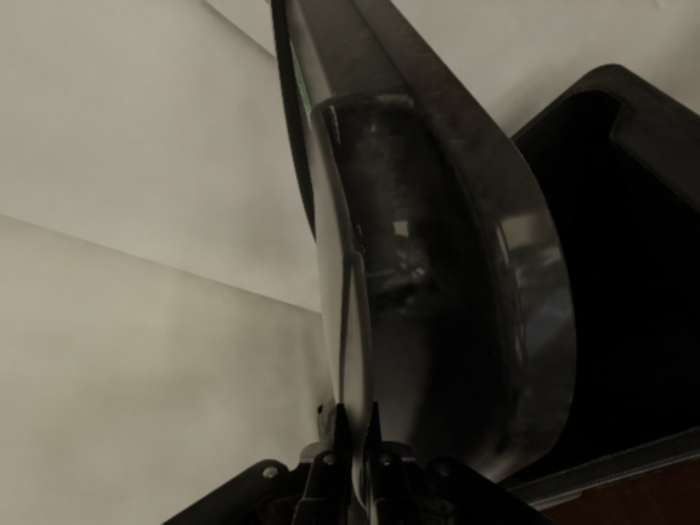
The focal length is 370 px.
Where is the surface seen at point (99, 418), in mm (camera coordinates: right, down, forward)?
(-419, 261, 621)

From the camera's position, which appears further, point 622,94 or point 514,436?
point 622,94

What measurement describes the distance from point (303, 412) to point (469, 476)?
0.869 meters

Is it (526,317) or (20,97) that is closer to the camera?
(526,317)

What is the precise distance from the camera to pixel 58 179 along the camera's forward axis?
0.655 meters

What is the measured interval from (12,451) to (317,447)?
0.645 m

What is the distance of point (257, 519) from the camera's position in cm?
12.2

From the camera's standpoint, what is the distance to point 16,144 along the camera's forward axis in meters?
0.595

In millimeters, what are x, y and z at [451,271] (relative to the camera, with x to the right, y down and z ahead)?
(28, 3, 101)

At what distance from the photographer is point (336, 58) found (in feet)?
0.454

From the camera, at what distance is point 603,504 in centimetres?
101.6

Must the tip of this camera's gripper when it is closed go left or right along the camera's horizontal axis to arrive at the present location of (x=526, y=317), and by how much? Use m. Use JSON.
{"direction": "right", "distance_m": 0.037}

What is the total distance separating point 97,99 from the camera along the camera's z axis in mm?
561

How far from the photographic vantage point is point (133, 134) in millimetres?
612

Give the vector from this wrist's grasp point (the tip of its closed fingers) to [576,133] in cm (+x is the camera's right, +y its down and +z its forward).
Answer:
(36.8, -28.5, 42.7)

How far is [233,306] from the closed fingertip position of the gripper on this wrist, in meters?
0.833

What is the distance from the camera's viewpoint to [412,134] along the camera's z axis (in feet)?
0.376

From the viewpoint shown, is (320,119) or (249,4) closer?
(320,119)

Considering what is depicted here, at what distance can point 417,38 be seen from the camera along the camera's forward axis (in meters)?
0.139

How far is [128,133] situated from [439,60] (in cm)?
64.0

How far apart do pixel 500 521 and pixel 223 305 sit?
2.954ft

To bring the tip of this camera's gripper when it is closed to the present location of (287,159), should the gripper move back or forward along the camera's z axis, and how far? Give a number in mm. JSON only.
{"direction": "forward", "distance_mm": 531}

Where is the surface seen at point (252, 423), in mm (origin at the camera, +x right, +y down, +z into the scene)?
(-213, 351, 803)

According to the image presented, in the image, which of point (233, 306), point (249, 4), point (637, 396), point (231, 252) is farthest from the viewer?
point (637, 396)

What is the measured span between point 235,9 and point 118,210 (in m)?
0.452

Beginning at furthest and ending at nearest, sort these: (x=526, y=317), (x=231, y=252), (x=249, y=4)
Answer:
(x=231, y=252), (x=249, y=4), (x=526, y=317)

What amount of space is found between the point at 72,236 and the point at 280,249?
421mm
